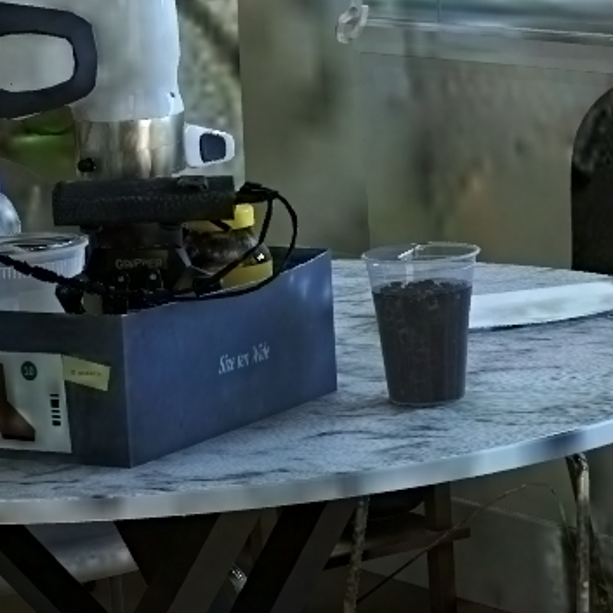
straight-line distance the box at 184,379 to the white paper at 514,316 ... 0.53 m
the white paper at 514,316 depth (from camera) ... 3.15 m
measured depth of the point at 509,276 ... 3.40 m
